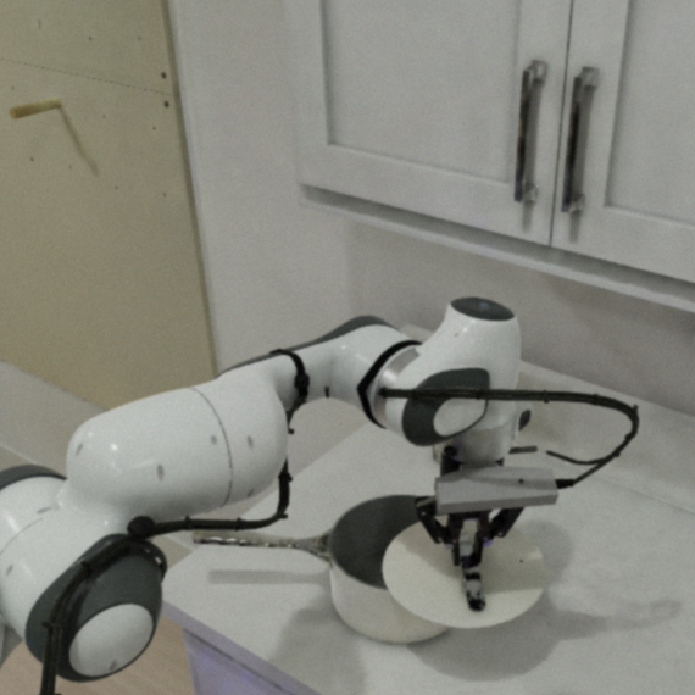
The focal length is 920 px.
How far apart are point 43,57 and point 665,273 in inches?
61.31

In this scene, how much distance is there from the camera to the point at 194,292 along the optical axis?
2072 mm

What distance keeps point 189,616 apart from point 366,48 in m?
0.80

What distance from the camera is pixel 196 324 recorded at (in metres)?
2.12

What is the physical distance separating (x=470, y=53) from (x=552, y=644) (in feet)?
2.50

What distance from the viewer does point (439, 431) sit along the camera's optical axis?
36.34 inches

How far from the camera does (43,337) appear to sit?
258.3 cm

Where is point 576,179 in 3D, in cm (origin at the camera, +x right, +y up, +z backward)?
(25.2, 18.3, -101.6)

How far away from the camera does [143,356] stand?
2.31 metres

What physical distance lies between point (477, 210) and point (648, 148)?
22.4cm

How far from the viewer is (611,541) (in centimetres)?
138.8

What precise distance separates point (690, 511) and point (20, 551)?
3.589 feet

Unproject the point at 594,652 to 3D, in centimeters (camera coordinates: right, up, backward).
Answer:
(33.4, -41.3, -119.2)

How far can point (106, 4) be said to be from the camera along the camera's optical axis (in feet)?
6.15

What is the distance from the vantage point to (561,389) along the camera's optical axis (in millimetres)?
1518

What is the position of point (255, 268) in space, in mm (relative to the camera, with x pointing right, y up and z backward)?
(-188, 159, -1940)

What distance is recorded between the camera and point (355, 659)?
1204mm
